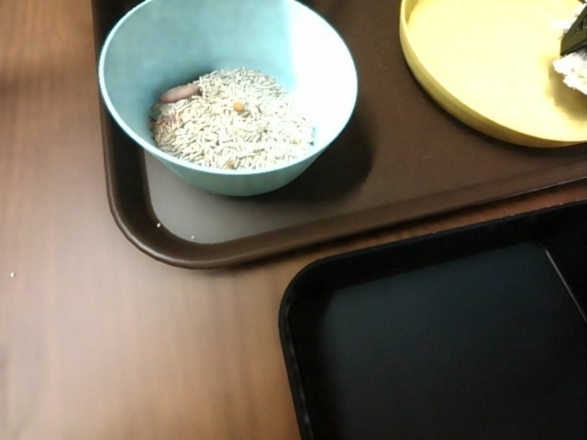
**Could you estimate how much farther the spot at pixel (543,134) is from the camera than the light blue bowl at (186,40)? (in cm) Leave out the unit.**
4.1

**Could you estimate how much farther the spot at pixel (44,228) is from the camera than the spot at pixel (169,437)? (in cm) Leave out the unit.**
2.5

**Could you estimate how much farther the spot at pixel (463,204) is from the camera than the spot at pixel (333,346)? (in cm) Leave out the unit.**
2.2

